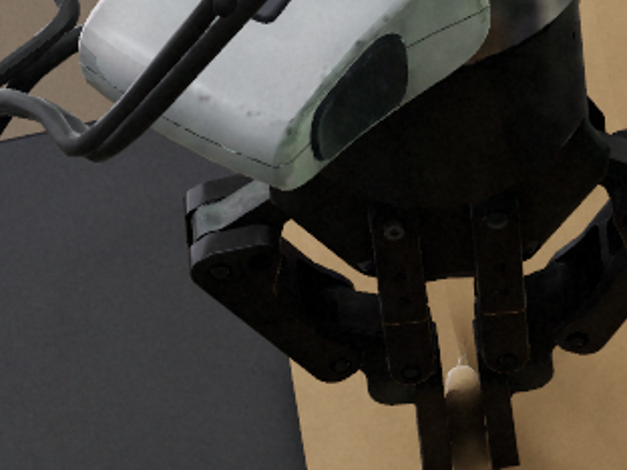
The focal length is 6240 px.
Depth of the surface at x=396, y=468 from the viewer in m?
Answer:
Estimated at 1.73 m.
Less than 4 m from the camera: is that where the surface at x=262, y=446 is? Answer yes or no.
Answer:
yes
Depth-wise, which is further back, the surface at x=125, y=219 or the surface at x=421, y=246?
Answer:
That's the surface at x=125, y=219.
What distance is the surface at x=173, y=458 from the camera at in m?
Answer:
The surface at x=173, y=458 sits about 1.75 m away.
How far off is the surface at x=573, y=9 from whoever took this picture in m?
Answer:
1.48 m from the camera.
What's the spatial distance between the surface at x=324, y=115 and the surface at x=421, y=246 in m?
Answer:
Just about 0.13 m.
